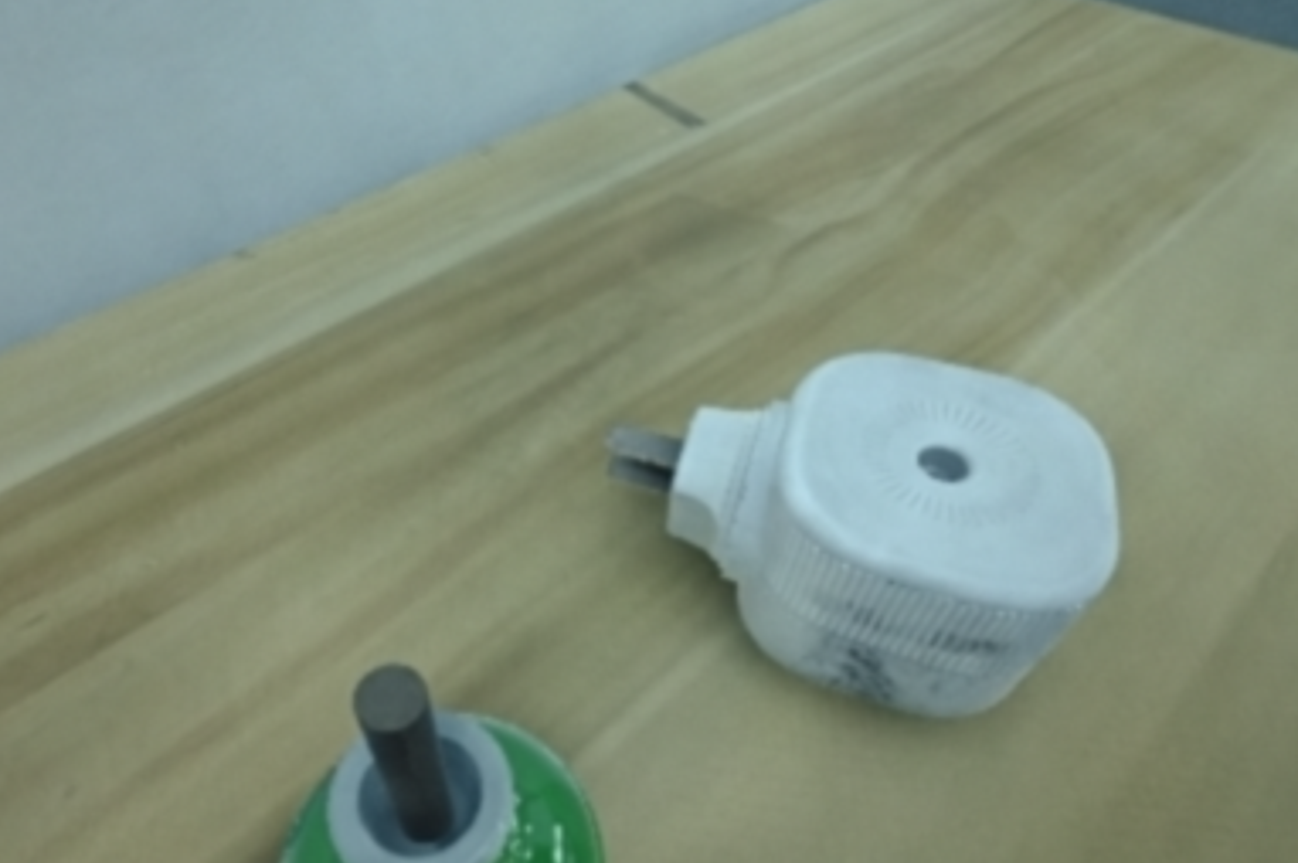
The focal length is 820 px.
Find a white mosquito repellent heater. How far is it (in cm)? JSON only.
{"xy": [908, 535], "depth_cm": 12.9}
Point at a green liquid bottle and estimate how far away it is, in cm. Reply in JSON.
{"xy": [480, 827], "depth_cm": 9.0}
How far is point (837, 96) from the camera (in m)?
0.327
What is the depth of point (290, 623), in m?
0.169
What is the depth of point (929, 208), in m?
0.272
